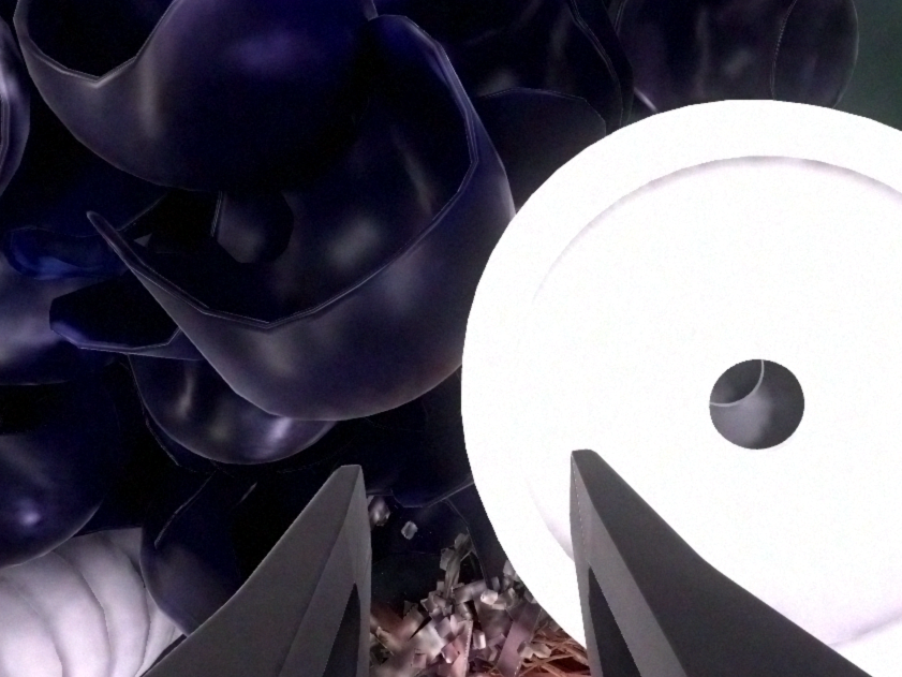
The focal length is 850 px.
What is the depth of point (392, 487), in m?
0.378
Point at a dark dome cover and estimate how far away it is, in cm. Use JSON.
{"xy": [266, 45], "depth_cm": 21.8}
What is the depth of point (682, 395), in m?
0.147
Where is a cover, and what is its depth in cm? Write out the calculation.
Position in the image: (354, 315)
Endpoints: (194, 345), (491, 141)
Size in pixels = √((491 − 194)² + (345 − 141)²) = 360 px
Actual size ≈ 8.5 cm
Depth = focal length × actual size / size in pixels = 850 × 8.5 / 360 = 20.1 cm
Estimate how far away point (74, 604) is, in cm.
39.2
